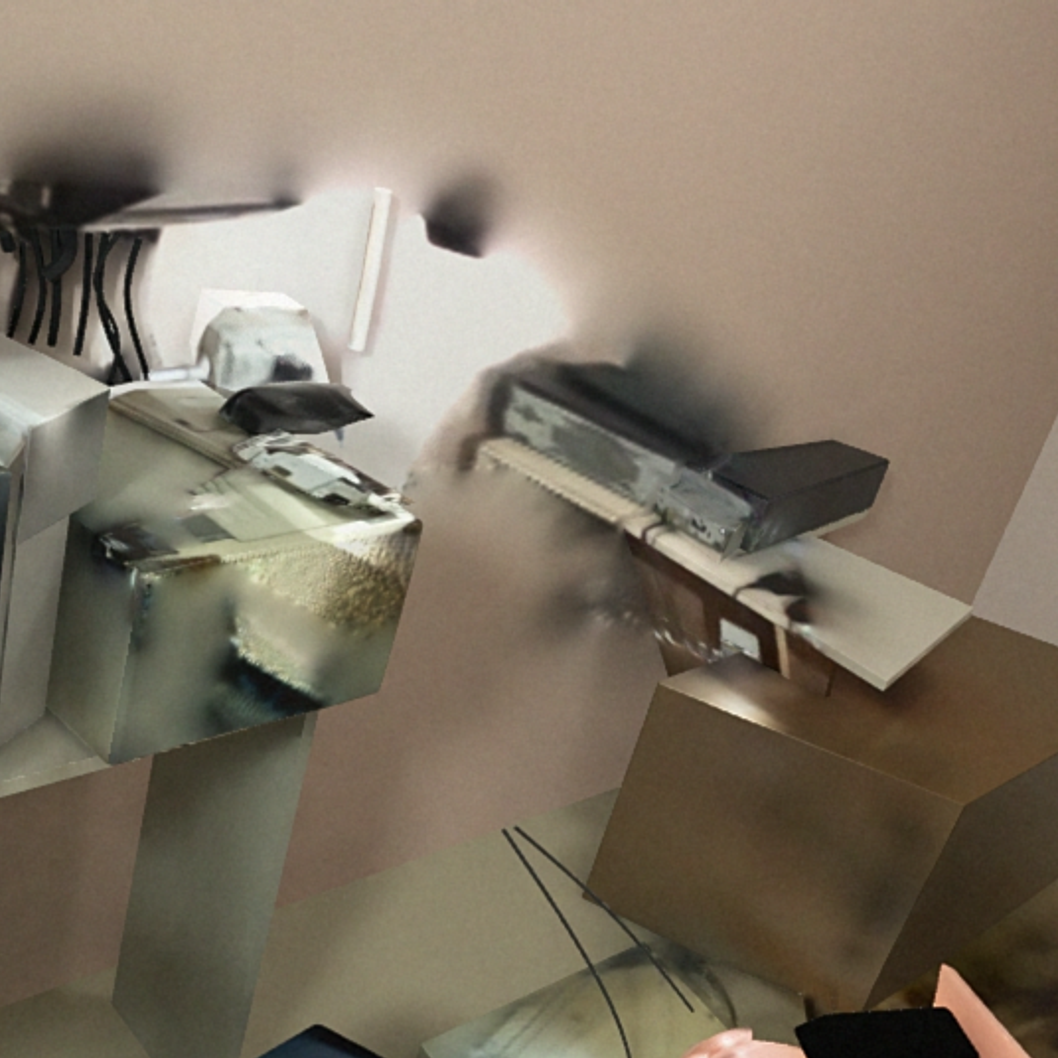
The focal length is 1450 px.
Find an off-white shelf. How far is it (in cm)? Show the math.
Position in the image: (875, 634)
Endpoints: (647, 609), (958, 600)
Span in the image = √((958 − 647)² + (609 − 600)²) = 311 px
Real span ≈ 56.0 cm
Depth = focal length × real span / span in the image = 1450 × 56.0 / 311 = 261.1 cm
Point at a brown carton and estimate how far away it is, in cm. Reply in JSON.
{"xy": [889, 784], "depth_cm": 238.1}
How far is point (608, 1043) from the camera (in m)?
2.270
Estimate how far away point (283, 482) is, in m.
1.500
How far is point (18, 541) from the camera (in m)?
1.242
